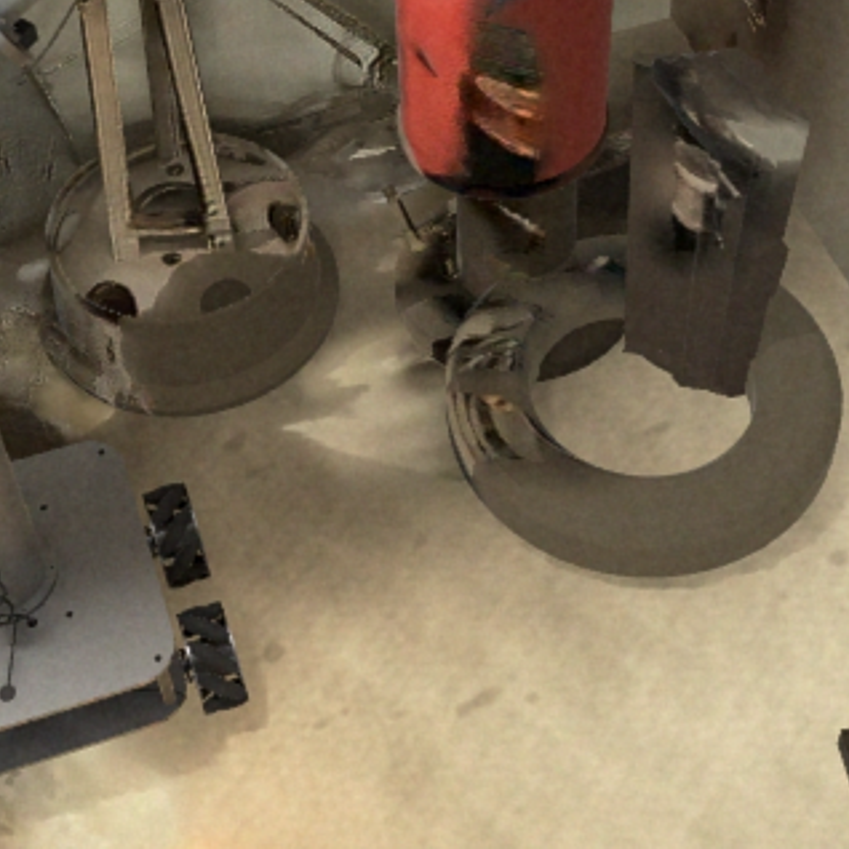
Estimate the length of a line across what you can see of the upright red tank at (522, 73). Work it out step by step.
Actual span ≈ 35.8 cm
Edge pixels: (398, 73), (608, 73)
Apparent span = 608 − 398 = 210 px
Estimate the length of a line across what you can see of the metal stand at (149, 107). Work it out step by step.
Actual span ≈ 20.1 cm
Edge pixels: (93, 118), (205, 98)
Apparent span = √((205 − 93)² + (118 − 98)²) = 114 px
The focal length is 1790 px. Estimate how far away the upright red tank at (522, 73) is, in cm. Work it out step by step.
Distance = focal length × actual span / apparent span = 1790 × 35.8 / 210 = 305.2 cm
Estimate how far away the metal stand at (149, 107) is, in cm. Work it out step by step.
Distance = focal length × actual span / apparent span = 1790 × 20.1 / 114 = 315.6 cm
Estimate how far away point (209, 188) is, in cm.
329.1
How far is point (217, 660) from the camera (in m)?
2.96
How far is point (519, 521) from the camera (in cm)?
322.5
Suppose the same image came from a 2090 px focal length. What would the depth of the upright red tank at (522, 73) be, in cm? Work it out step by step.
Distance = focal length × actual span / apparent span = 2090 × 35.8 / 210 = 356.3 cm
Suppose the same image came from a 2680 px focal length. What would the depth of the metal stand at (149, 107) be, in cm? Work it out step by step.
Distance = focal length × actual span / apparent span = 2680 × 20.1 / 114 = 472.5 cm
